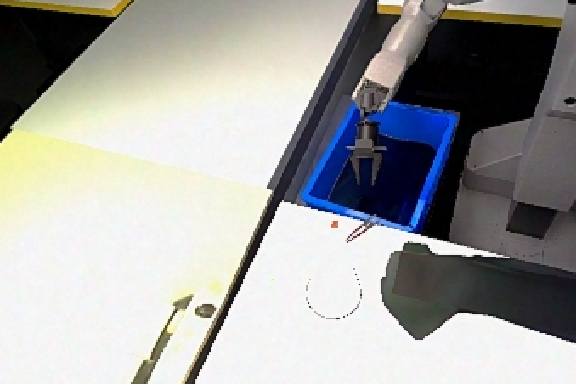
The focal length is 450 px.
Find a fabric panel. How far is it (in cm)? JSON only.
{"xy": [468, 293], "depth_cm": 98.5}
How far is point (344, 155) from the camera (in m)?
1.57
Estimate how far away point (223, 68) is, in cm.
171.0
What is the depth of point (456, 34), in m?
2.74
